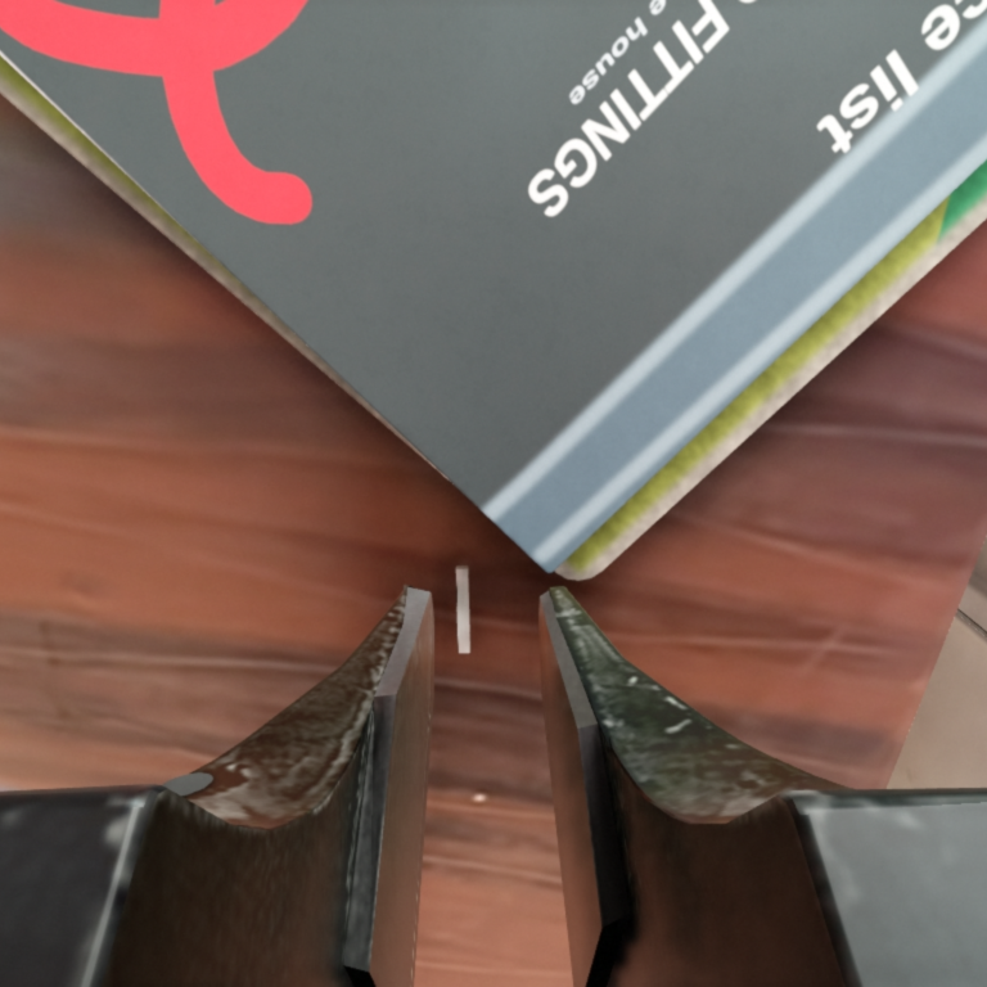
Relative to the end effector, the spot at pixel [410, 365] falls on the left.
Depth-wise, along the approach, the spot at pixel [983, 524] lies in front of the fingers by 0.015 m.
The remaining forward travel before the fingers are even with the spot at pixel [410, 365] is 0.019 m.
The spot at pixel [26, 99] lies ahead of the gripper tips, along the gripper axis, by 0.044 m.
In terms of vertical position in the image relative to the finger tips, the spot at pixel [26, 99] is further up.
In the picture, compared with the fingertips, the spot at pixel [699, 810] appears lower.
